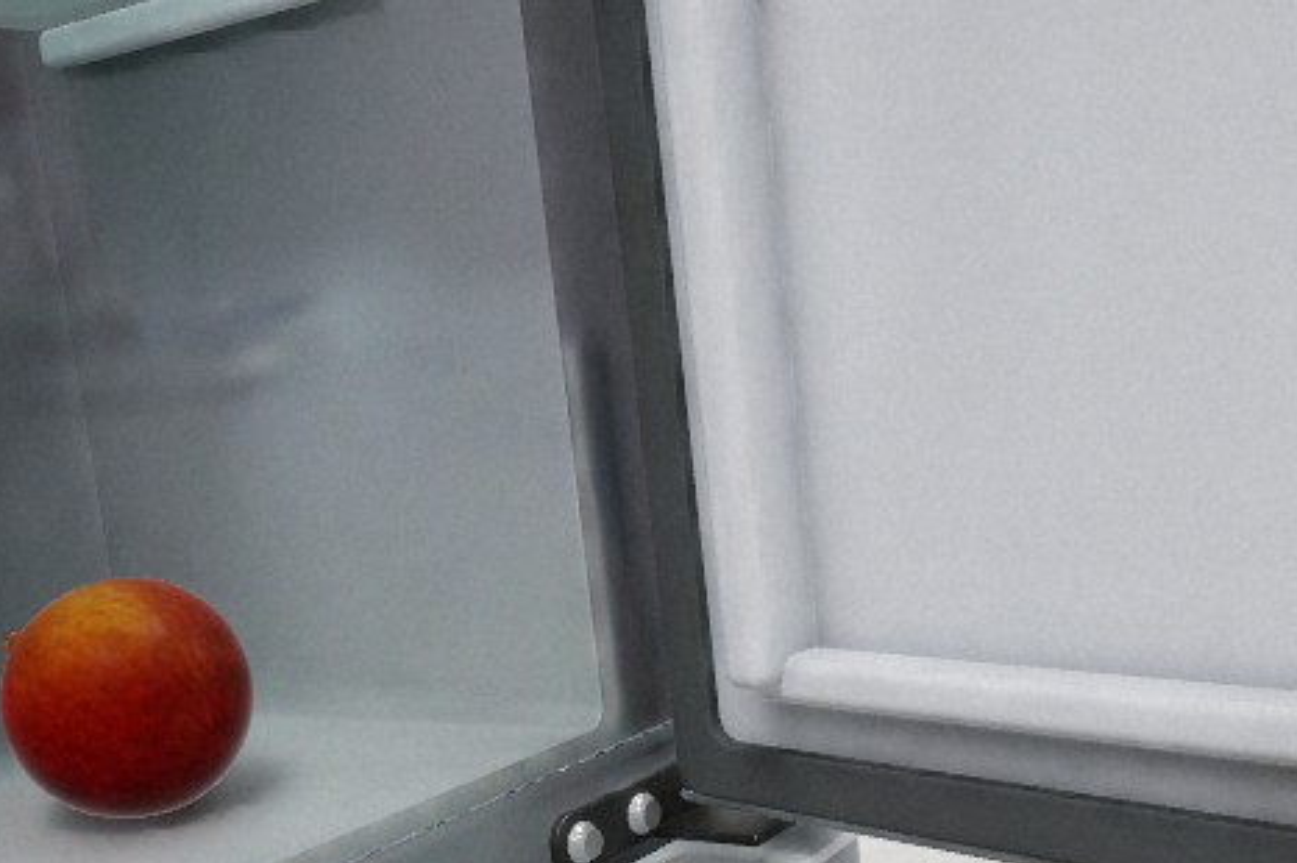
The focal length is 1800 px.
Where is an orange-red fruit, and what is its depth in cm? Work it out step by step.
Location: (160, 716)
Edge pixels: (0, 697), (253, 697)
Apparent size = 253 - 0 = 253 px
Real size: about 7.0 cm
Distance from the camera = focal length * real size / apparent size = 1800 * 7.0 / 253 = 49.8 cm
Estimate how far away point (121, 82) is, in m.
0.651
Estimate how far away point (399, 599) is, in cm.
63.0
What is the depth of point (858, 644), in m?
0.530
